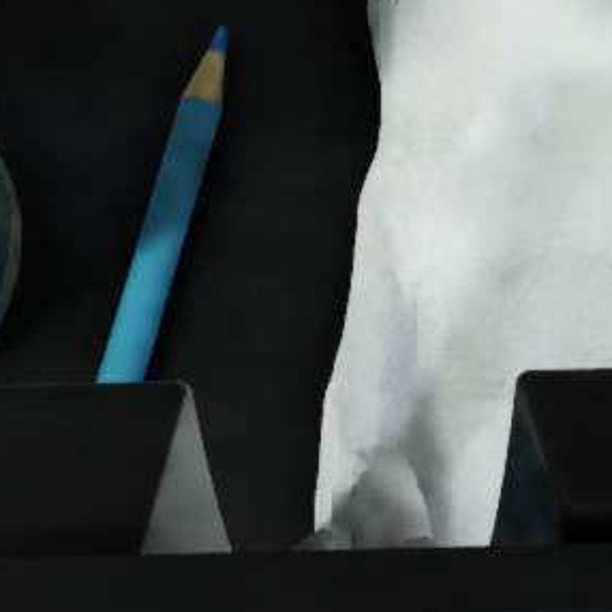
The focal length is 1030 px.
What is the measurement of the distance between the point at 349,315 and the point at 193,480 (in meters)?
0.106

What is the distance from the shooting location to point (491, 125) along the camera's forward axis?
15.4cm

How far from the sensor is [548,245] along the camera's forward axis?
0.516ft

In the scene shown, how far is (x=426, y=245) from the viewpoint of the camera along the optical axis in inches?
6.25

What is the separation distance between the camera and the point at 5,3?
18.1cm

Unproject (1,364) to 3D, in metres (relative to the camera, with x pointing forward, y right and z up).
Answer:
(0.174, -0.050, -0.009)

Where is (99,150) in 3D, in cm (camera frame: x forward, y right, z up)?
(17.7, -3.6, 2.7)

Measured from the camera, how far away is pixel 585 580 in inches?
1.57

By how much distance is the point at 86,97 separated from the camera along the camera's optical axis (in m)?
0.178

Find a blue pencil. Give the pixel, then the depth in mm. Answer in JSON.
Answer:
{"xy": [167, 191], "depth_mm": 168}

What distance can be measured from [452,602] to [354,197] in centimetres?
13.8

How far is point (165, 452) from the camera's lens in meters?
0.048

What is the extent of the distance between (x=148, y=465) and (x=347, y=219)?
12.9cm

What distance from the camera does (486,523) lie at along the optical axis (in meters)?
0.159
